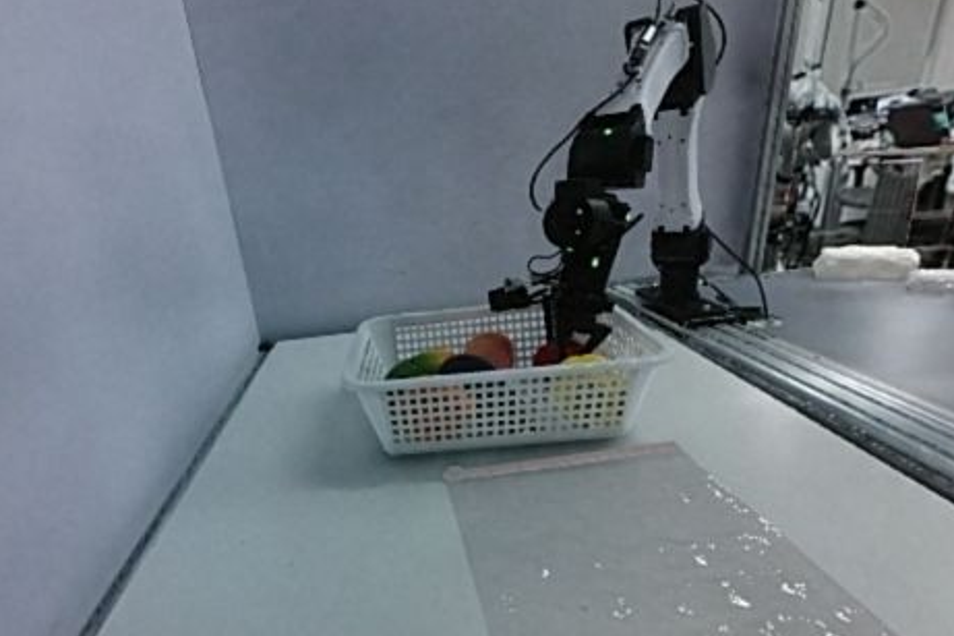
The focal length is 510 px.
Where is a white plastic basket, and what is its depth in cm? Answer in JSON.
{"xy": [377, 340], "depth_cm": 74.4}
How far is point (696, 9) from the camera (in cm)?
62.0
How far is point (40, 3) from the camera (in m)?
0.47
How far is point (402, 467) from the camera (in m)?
0.57
